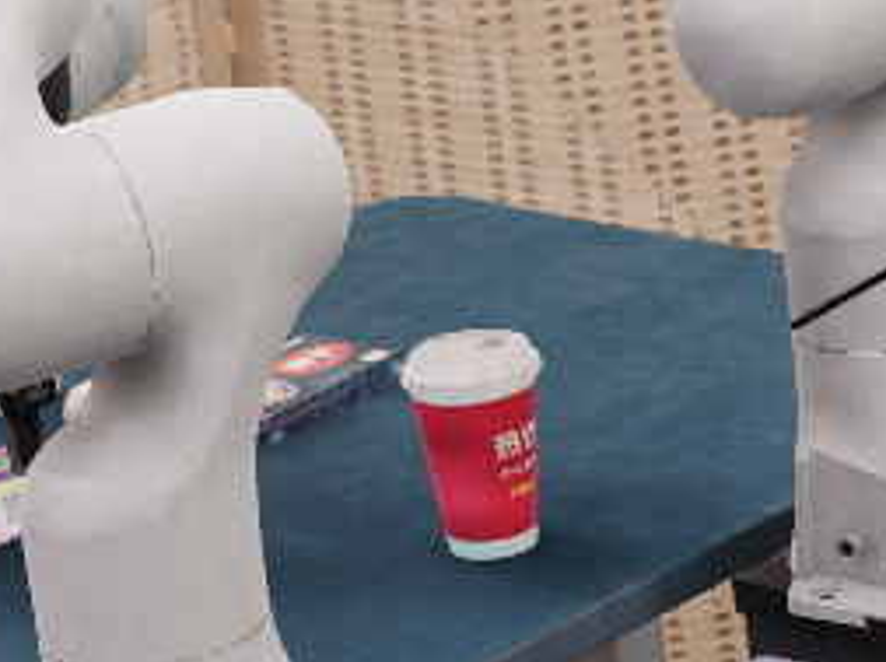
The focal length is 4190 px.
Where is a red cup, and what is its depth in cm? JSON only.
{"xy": [495, 523], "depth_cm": 244.0}
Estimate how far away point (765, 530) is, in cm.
246.3
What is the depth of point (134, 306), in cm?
190.1
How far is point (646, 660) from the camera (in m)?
2.88
